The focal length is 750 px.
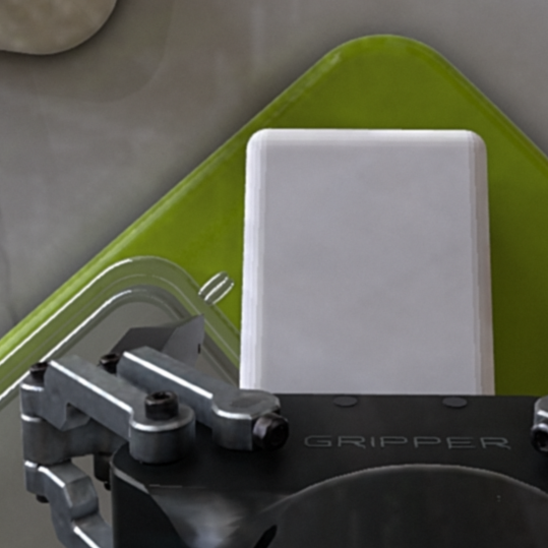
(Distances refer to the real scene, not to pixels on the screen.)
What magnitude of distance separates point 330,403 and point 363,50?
0.247m

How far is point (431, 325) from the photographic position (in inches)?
10.30

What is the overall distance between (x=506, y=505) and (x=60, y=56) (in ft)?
1.207

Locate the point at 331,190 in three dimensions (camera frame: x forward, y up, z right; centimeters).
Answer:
(26.7, 3.0, 2.1)

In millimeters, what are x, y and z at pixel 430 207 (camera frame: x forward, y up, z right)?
(264, 24, 56)

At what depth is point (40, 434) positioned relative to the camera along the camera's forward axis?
0.157m

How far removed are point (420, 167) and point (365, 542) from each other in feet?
0.662

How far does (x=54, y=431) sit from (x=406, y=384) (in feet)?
0.448

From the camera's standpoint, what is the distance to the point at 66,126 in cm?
39.3

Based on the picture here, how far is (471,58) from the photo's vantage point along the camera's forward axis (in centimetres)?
37.1

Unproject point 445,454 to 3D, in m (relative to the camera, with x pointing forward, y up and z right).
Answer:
(0.120, -0.028, 0.027)

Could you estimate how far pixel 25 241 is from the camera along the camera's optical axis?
393 millimetres

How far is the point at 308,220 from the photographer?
0.267 metres

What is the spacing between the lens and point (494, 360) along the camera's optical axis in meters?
0.335

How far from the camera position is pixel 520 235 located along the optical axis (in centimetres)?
33.6

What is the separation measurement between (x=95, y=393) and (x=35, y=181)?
0.932 ft

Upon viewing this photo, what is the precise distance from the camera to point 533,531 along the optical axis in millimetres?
82
